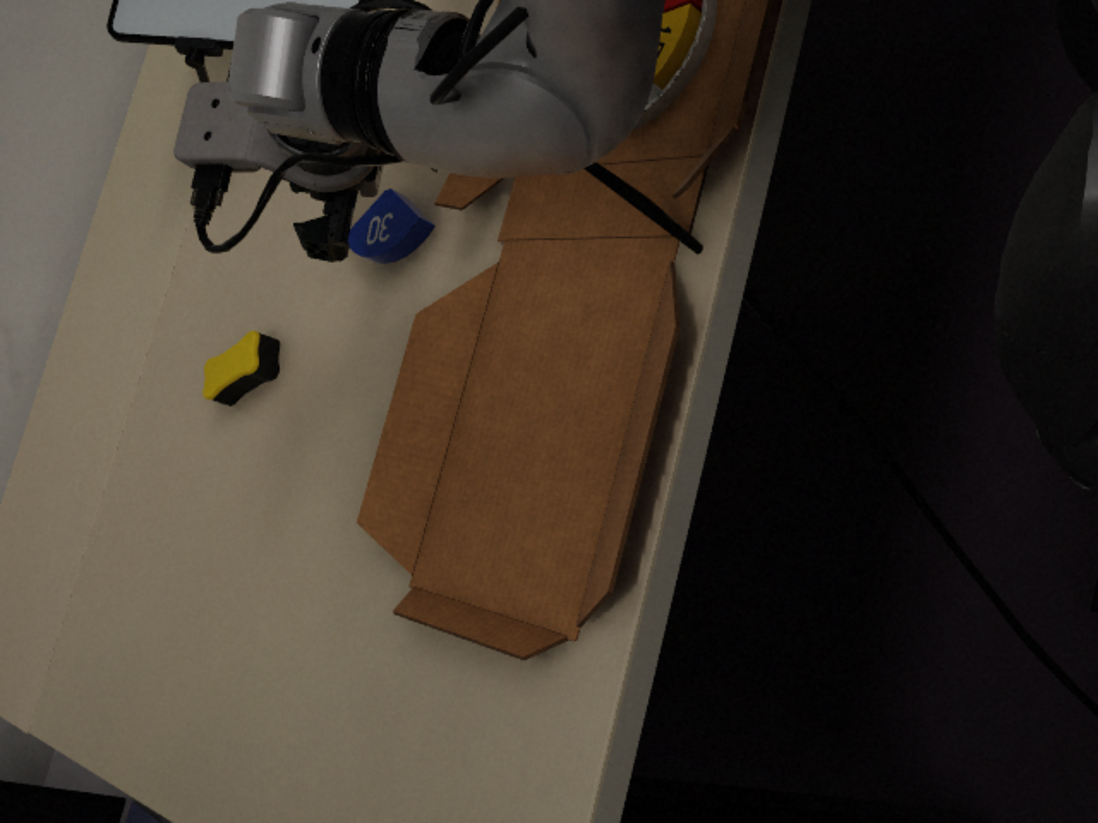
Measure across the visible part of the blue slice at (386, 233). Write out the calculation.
Actual size ~ 5.3 cm
Opposite edges: (363, 257), (415, 205)
Apparent size = sqrt((415 - 363)**2 + (257 - 205)**2) = 74 px
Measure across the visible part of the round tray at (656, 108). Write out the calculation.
Actual size ~ 7.3 cm
Opposite edges: (648, 121), (717, 8)
Apparent size = sqrt((717 - 648)**2 + (121 - 8)**2) = 132 px
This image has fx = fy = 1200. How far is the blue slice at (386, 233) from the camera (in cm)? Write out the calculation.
Depth = focal length * actual size / apparent size = 1200 * 5.3 / 74 = 85.9 cm
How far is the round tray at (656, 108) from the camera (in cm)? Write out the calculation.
Depth = focal length * actual size / apparent size = 1200 * 7.3 / 132 = 66.4 cm
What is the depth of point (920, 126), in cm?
149.2
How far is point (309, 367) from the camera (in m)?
0.881
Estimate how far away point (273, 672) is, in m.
0.807
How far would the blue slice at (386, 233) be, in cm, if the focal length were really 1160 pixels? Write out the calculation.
Depth = focal length * actual size / apparent size = 1160 * 5.3 / 74 = 83.1 cm
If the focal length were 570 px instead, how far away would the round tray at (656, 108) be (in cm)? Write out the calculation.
Depth = focal length * actual size / apparent size = 570 * 7.3 / 132 = 31.5 cm
